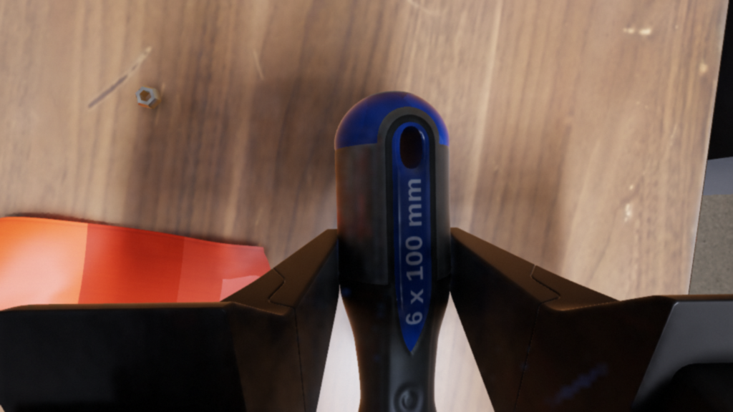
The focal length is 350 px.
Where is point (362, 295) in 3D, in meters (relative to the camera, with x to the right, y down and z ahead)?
(-0.001, 0.024, 0.092)

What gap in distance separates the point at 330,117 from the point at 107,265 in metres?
0.118

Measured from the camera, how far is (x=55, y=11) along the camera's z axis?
0.506 feet

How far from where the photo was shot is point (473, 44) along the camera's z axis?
6.33 inches

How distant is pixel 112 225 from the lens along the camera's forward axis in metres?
0.155

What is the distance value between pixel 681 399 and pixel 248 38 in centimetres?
17.7

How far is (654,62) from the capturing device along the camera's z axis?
164mm

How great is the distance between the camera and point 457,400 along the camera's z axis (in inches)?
6.29

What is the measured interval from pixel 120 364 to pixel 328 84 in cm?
14.0

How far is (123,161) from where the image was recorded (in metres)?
0.155

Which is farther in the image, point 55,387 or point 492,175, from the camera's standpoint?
point 492,175

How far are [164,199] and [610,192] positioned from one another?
0.672ft

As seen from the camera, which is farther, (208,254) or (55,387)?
(208,254)

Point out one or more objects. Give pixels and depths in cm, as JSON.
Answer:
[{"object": "hex nut", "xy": [156, 101], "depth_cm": 15.2}]

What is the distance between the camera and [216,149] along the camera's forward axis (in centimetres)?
15.6

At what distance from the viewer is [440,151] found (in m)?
0.093

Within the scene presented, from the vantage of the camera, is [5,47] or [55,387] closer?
[55,387]

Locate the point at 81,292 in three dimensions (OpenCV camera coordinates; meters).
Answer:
(-0.125, 0.038, 0.152)
